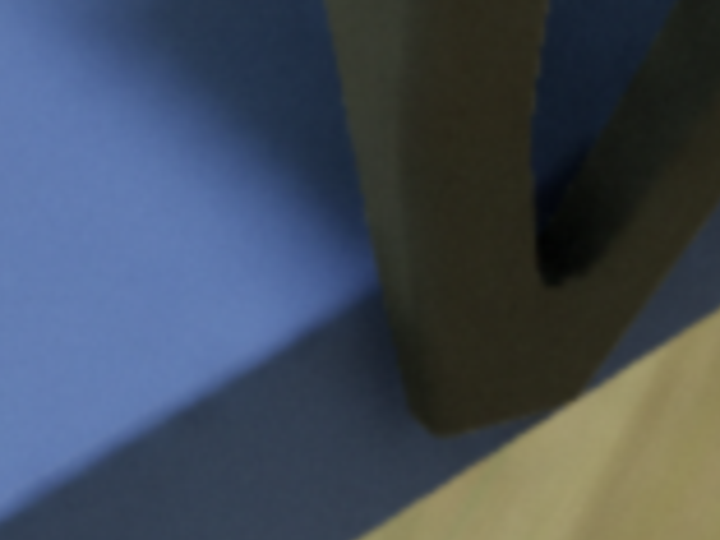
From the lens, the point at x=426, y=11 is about 16.8 cm away.
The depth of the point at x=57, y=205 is 21.1 cm.
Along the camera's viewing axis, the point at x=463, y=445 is 21.5 cm out.
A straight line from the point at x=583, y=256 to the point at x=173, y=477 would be 3.5 cm long.
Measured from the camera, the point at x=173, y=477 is 19.8 cm away.
